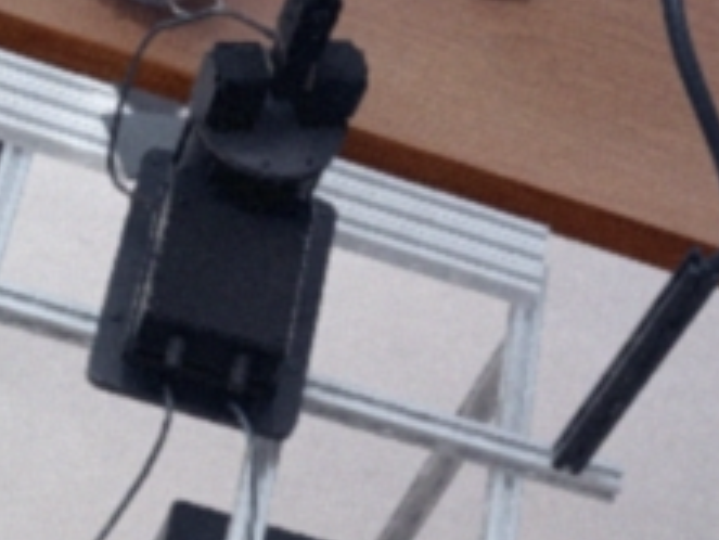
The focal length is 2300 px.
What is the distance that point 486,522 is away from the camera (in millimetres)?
1471

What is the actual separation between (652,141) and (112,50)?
396 mm

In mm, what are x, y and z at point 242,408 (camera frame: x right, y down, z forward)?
(-72, 85, 1414)

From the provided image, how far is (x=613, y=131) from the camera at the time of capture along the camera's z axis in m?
1.66

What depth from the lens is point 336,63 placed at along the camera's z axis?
1397 millimetres

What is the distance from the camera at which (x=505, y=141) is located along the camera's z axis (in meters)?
1.62

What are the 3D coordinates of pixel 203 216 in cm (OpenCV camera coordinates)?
(-9.5, -3.3, 140.6)

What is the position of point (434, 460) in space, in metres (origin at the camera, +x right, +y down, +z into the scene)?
(0.055, 0.139, 1.678)

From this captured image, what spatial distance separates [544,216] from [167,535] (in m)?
0.36

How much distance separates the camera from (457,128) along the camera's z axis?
1619 mm

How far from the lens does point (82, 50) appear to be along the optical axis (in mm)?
1572

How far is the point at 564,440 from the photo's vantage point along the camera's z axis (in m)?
1.47

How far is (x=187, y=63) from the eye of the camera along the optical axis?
157.8 centimetres

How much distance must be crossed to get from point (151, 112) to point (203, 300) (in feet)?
0.70

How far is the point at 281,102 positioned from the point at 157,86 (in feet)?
0.60

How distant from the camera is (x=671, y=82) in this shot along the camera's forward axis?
5.612 feet

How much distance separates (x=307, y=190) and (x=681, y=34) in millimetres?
306

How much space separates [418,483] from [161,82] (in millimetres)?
361
